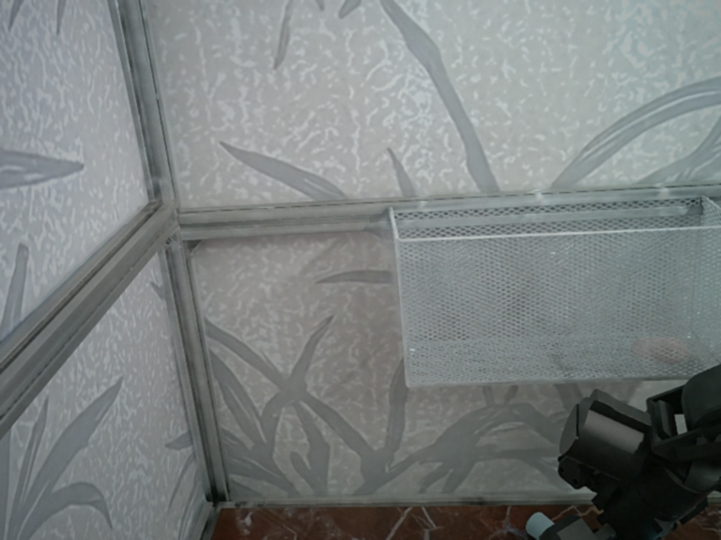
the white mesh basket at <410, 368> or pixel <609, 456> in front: Pixel <609, 456>
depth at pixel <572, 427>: 0.711 meters
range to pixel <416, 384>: 0.852 meters
